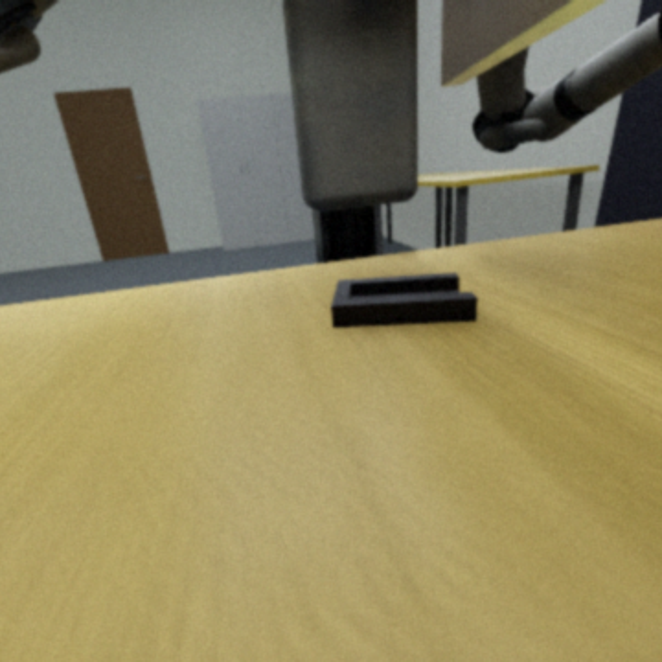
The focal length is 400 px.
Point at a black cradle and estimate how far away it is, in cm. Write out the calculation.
Pixel: (410, 308)
Edge pixels: (331, 304), (475, 296)
Size in the image = sqrt((475 - 331)^2 + (304 - 296)^2) = 144 px
Real size ≈ 7.8 cm
Distance from the camera = focal length * real size / size in the image = 400 * 7.8 / 144 = 21.7 cm
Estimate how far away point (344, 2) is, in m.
0.490
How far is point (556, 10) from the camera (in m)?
0.161
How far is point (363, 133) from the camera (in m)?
0.545
